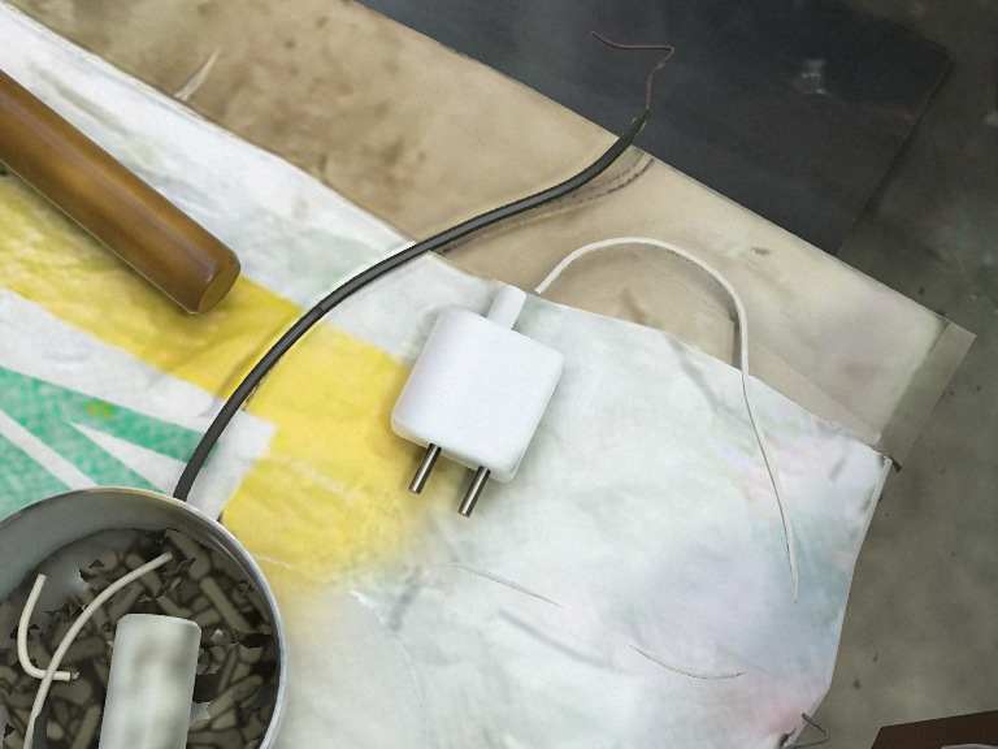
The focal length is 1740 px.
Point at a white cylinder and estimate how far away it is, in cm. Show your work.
Location: (152, 719)
Edges: (109, 678), (193, 690)
Size in the image = sqrt((193 - 109)^2 + (690 - 678)^2) = 85 px
True size ≈ 2.7 cm
Distance = focal length * true size / size in the image = 1740 * 2.7 / 85 = 55.3 cm
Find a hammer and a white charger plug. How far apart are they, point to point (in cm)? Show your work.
Hammer: pixel (199, 267), depth ≈ 60.6 cm
White charger plug: pixel (442, 408), depth ≈ 60.5 cm
Difference across the image ≈ 9.8 cm
Depth difference = 60.6 - 60.5 = 0.1 cm
Distance = sqrt(difference across the image^2 + depth difference^2) = sqrt(9.8^2 + 0.1^2) = 9.8 cm
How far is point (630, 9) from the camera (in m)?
1.053
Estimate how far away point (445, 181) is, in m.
0.662
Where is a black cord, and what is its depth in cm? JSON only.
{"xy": [178, 493], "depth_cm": 59.9}
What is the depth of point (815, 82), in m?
1.046
